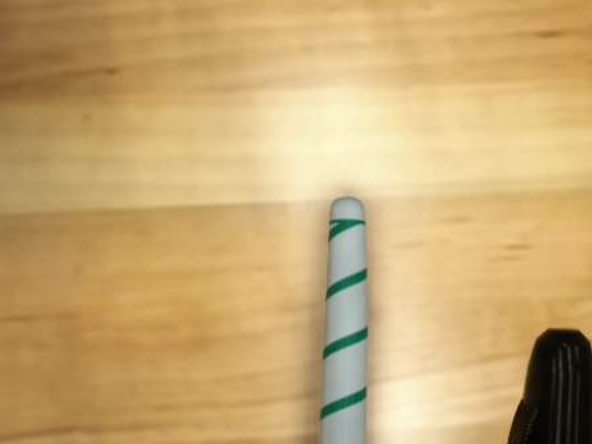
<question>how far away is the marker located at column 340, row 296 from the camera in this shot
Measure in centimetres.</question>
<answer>25.0 centimetres.</answer>
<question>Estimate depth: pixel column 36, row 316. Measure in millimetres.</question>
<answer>253 millimetres.</answer>
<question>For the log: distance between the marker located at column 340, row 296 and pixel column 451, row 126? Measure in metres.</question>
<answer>0.049 metres.</answer>
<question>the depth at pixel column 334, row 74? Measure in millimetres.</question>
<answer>266 millimetres.</answer>
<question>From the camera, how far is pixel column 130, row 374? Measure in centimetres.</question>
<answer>25.2 centimetres.</answer>
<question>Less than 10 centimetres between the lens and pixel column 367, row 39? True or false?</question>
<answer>False.</answer>
